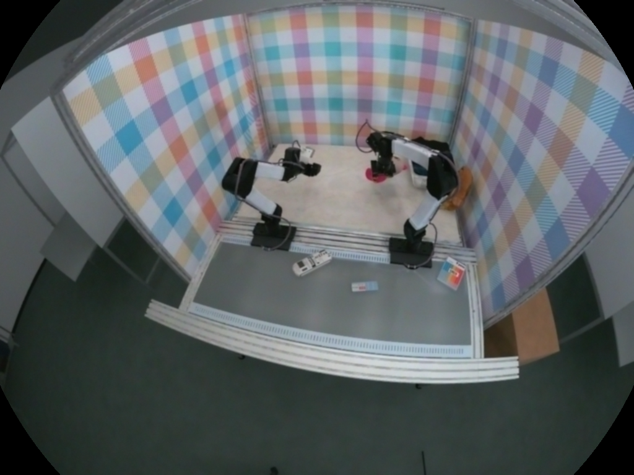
Q: Distance, the point at (397, 114) to the newsprint patterned case near (325, 256), in cm?
A: approx. 97 centimetres
Q: Depth estimate for the newsprint patterned case near (325, 256), please. I need it in cm.
A: approx. 96 centimetres
Q: What's the 3D distance the point at (537, 252) to the point at (230, 81), in cm?
A: approx. 147 centimetres
